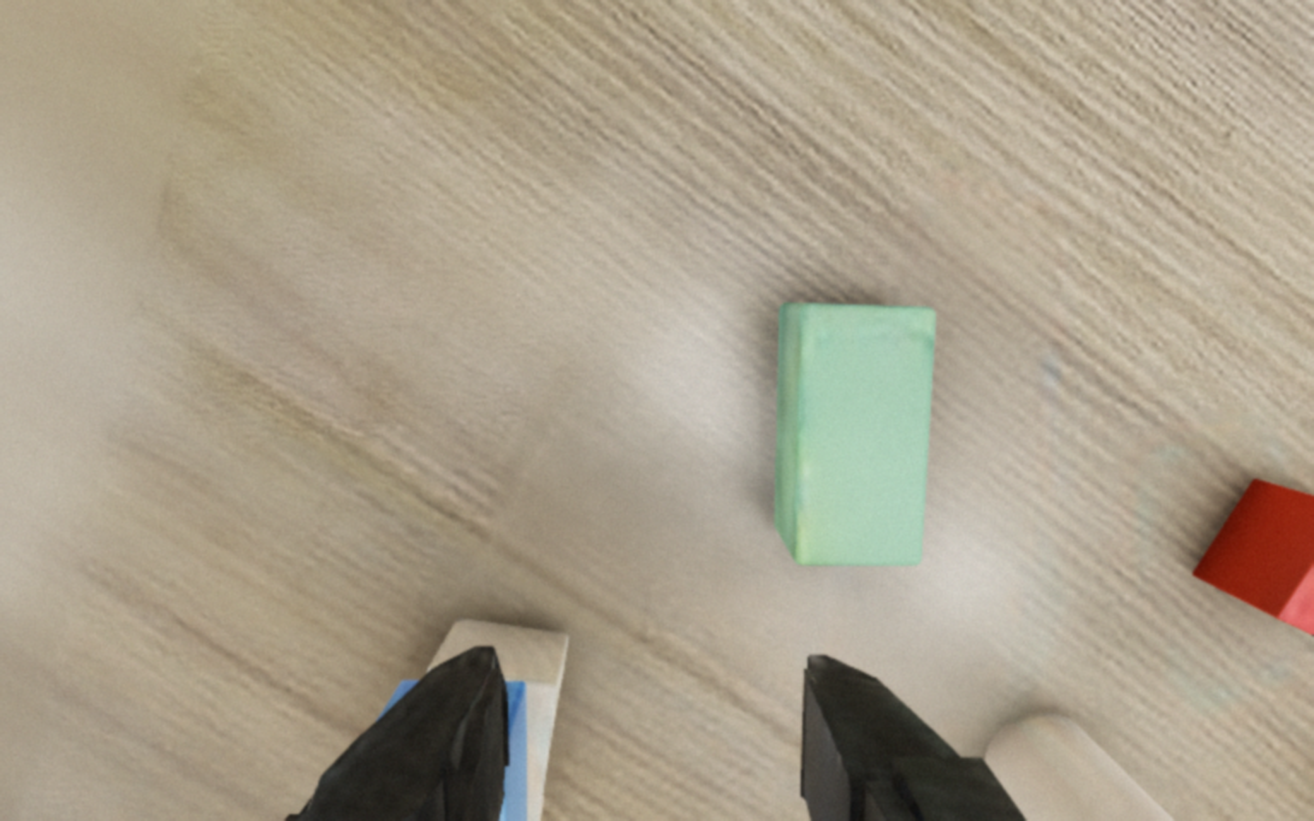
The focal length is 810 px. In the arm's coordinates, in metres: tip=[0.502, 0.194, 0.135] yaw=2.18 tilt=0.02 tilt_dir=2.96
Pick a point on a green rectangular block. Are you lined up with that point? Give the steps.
Green rectangular block: at (880, 358)
Where the gripper would land: (651, 574)
Error right in the picture ≈ 0.048 m
Error up in the picture ≈ 0.059 m
Picture right, in the arm's axes = (cos(yaw), sin(yaw)) = (cos(2.18), sin(2.18)) = (-0.572, 0.820)
Picture up, in the arm's axes = (-sin(yaw), cos(yaw)) = (-0.820, -0.572)
Move = error right * picture right + error up * picture up = 0.048 * (-0.572, 0.820) + 0.059 * (-0.820, -0.572) = (-0.076, 0.006) m
Target = tip + move = (0.502, 0.194) + (-0.076, 0.006) = (0.426, 0.200) m
Length of the move = sqrt((-0.076)^2 + 0.006^2) = 0.076 m
Lined up (within 0.02 m)? 0.076 >= 0.02, so no
